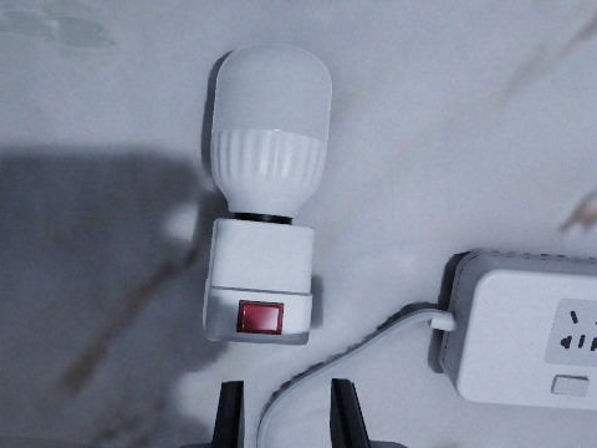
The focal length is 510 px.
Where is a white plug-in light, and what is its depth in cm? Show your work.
Location: (269, 290)
Edges: (254, 343), (265, 223)
Size in the image = √((265 − 254)² + (343 − 223)²) = 121 px
True size ≈ 4.6 cm
Distance from the camera = focal length × true size ÷ size in the image = 510 × 4.6 ÷ 121 = 19.4 cm
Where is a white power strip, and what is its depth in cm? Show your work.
Location: (593, 362)
Edges: (546, 406), (556, 256)
Size in the image = √((556 − 546)² + (406 − 256)²) = 150 px
True size ≈ 7.6 cm
Distance from the camera = focal length × true size ÷ size in the image = 510 × 7.6 ÷ 150 = 25.8 cm
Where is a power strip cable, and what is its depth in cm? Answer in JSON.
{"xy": [332, 366], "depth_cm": 27.9}
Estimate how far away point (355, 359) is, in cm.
28.4
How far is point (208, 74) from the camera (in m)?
0.242
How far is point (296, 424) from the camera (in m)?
0.296
